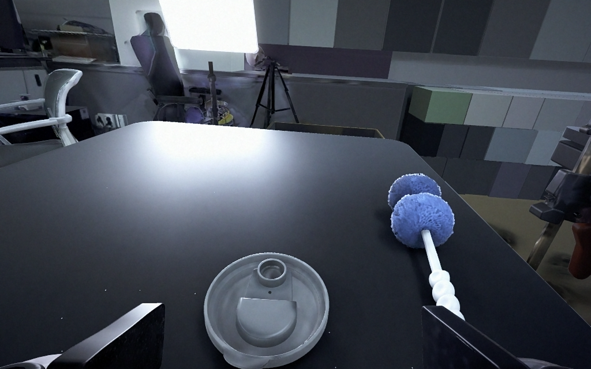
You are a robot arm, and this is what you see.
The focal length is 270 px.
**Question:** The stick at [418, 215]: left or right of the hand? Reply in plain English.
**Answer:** From the hand's current position, the stick at [418, 215] is to the right.

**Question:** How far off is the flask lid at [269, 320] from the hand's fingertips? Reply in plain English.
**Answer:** The flask lid at [269, 320] is located 8.8 cm from the end effector's fingertips.

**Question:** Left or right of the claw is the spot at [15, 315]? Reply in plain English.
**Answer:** To center on the spot at [15, 315], the arm must translate left.

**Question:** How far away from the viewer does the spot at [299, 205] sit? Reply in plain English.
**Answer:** The range from the camera to the spot at [299, 205] is 35.8 cm.

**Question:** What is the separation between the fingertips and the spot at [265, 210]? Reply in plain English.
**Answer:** Distance from the fingertips to the spot at [265, 210]: 24.0 cm.

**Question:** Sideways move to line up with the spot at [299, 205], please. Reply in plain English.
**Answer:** I need to move sideways to line up with the spot at [299, 205], and the move is 0.6 cm right.

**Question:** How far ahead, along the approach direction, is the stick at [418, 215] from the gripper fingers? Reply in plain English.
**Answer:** Measured along the approach axis, the fingertips are short of the stick at [418, 215] by 15.5 cm.

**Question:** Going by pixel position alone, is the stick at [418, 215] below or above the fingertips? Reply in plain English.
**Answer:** In the image, the stick at [418, 215] is above the fingertips.

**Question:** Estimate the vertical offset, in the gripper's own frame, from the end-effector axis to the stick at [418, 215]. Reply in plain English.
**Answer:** The up/down offset of the stick at [418, 215] from the tool axis, in the end effector's frame, is 3.0 cm up.

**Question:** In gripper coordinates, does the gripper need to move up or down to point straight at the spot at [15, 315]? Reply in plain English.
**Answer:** For pointing at the spot at [15, 315], the required vertical shift in gripper coordinates is down.

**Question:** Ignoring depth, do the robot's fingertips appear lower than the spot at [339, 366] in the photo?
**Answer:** No.

